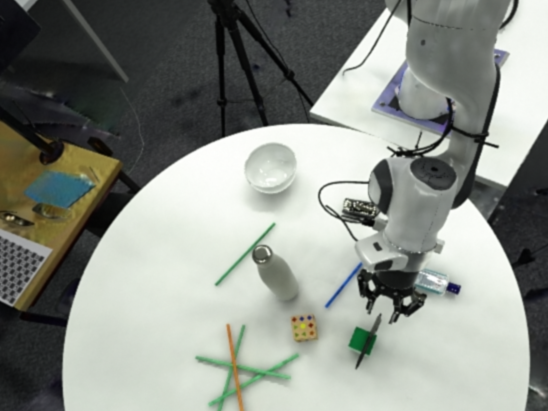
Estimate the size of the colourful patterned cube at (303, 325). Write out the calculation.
Physical span ≈ 5.9 cm
Opposite edges: (302, 315), (306, 340)
Span in the image = √((306 − 302)² + (340 − 315)²) = 25 px
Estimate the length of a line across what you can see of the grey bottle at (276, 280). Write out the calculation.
Physical span ≈ 6.5 cm
Opposite edges: (268, 287), (290, 269)
Span in the image = √((290 − 268)² + (287 − 269)²) = 28 px
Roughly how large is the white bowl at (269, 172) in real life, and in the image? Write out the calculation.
Physical span ≈ 15.5 cm
Opposite edges: (244, 167), (296, 167)
Span in the image = 296 − 244 = 52 px
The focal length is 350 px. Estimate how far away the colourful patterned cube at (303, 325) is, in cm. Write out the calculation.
Depth = focal length × physical span ÷ span in the image = 350 × 5.9 ÷ 25 = 82.6 cm
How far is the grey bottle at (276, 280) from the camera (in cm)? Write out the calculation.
Depth = focal length × physical span ÷ span in the image = 350 × 6.5 ÷ 28 = 81.2 cm
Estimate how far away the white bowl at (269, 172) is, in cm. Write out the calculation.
Depth = focal length × physical span ÷ span in the image = 350 × 15.5 ÷ 52 = 104.3 cm
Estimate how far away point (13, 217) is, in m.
1.262
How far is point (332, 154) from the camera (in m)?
1.049
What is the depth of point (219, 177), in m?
1.123
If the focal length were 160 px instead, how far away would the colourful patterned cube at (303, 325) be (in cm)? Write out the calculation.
Depth = focal length × physical span ÷ span in the image = 160 × 5.9 ÷ 25 = 37.8 cm
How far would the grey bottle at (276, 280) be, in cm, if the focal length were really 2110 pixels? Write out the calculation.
Depth = focal length × physical span ÷ span in the image = 2110 × 6.5 ÷ 28 = 489.8 cm
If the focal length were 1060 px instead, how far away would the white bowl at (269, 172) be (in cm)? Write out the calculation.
Depth = focal length × physical span ÷ span in the image = 1060 × 15.5 ÷ 52 = 316.0 cm
